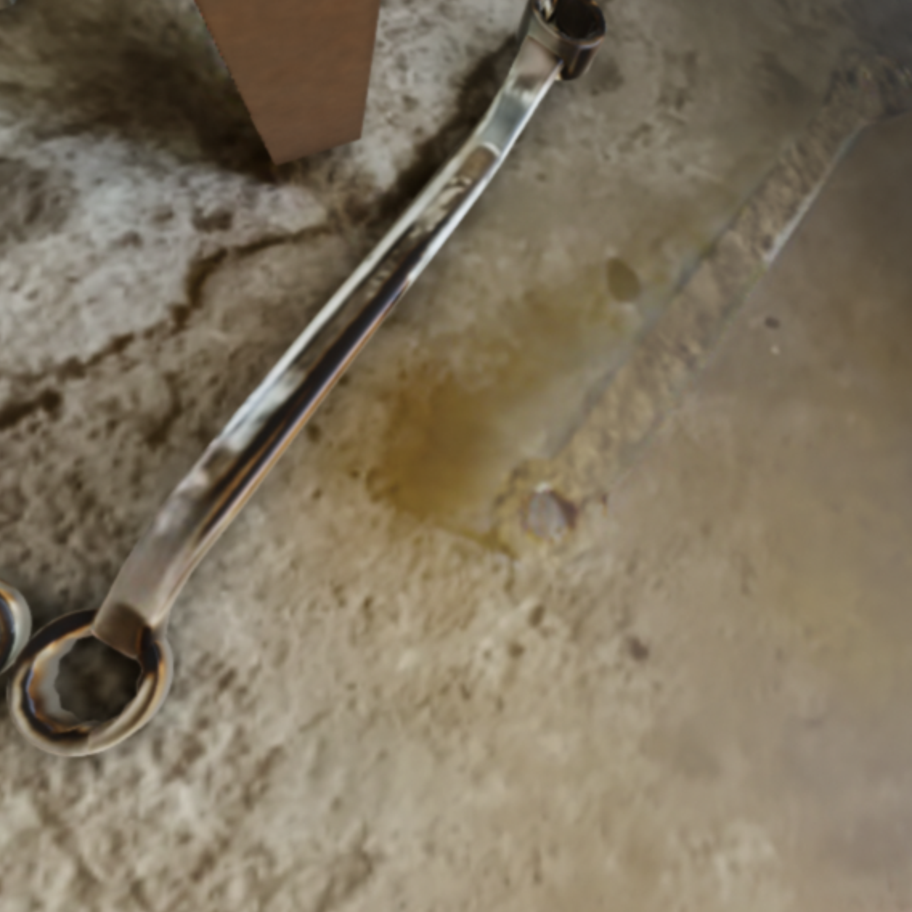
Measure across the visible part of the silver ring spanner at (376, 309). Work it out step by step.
Physical size ≈ 24.4 cm
Edge pixels: (38, 746), (603, 18)
Size in pixels = √((603 - 38)² + (746 - 18)²) = 922 px
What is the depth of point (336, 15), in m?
0.085
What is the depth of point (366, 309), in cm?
14.0
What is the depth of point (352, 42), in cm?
9.6
